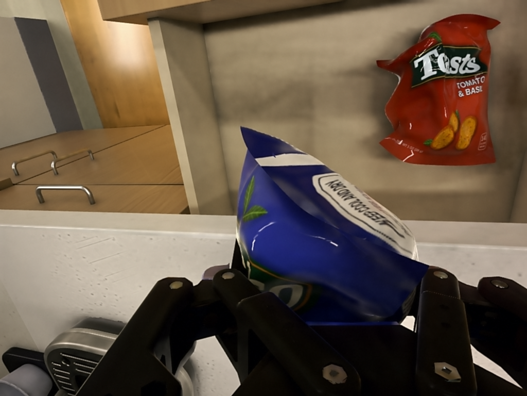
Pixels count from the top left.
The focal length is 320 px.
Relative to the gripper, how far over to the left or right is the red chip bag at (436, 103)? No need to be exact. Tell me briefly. 14 cm to the right, approximately.
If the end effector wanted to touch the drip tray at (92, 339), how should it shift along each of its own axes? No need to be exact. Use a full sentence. Shift 21 cm to the left, 17 cm down and 14 cm forward.
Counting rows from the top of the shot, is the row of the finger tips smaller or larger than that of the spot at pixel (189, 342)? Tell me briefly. The row number is smaller for the finger tips.
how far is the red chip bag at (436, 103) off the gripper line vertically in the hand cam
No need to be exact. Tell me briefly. The red chip bag at (436, 103) is 8 cm up.
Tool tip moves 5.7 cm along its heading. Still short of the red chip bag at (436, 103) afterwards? Yes.
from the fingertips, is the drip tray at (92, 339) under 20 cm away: No.
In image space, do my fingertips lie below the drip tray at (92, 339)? No.
